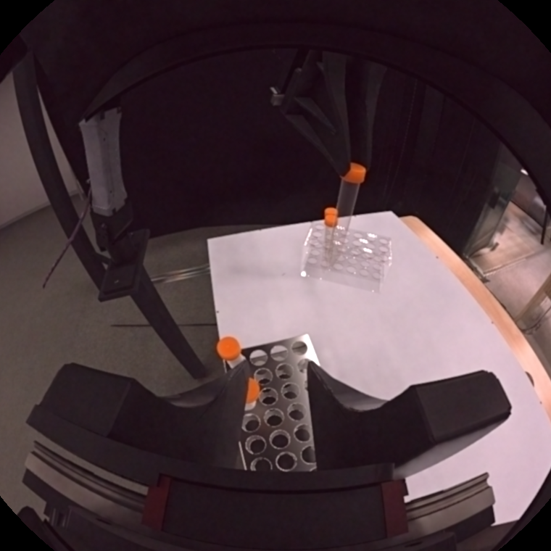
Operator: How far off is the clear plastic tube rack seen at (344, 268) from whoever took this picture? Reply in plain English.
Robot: I'd say 16.4 in.
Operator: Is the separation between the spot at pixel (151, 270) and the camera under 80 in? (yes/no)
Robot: Yes.
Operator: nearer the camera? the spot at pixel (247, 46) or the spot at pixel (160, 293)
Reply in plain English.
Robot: Looks like the spot at pixel (247, 46).
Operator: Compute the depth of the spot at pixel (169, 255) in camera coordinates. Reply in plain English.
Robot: 61.3 in, roughly.
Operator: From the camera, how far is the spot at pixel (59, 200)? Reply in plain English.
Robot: Somewhere near 32.0 in.
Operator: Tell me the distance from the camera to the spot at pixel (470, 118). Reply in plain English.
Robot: Close to 32.1 in.
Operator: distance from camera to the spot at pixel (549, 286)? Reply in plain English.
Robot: Roughly 29.4 in.
